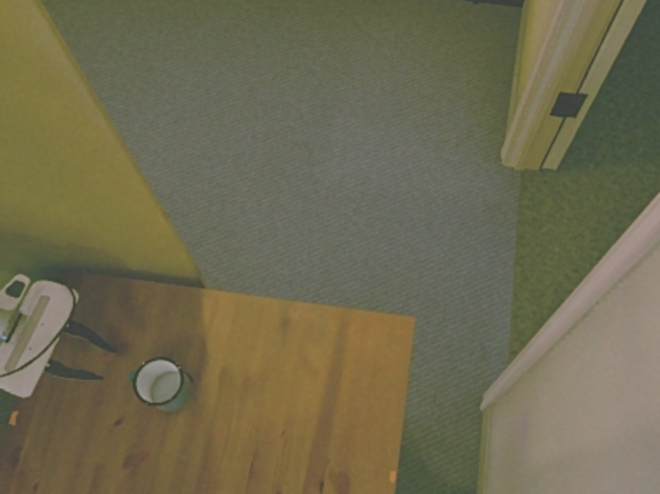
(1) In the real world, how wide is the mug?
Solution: 8.8 cm
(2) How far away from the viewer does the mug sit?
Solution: 117.1 cm
